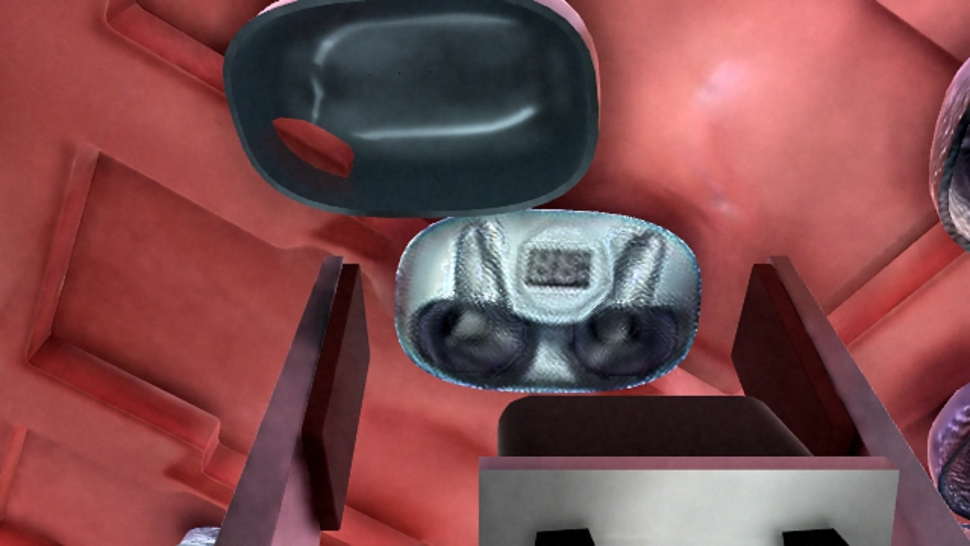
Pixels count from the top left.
For alignment with the dark grey case at (497, 105), the direction of travel is left.
From where the picture was taken, the spot at (249, 58) is about 138 millimetres away.
From the viewpoint of this photo, the dark grey case at (497, 105) is 147 millimetres away.
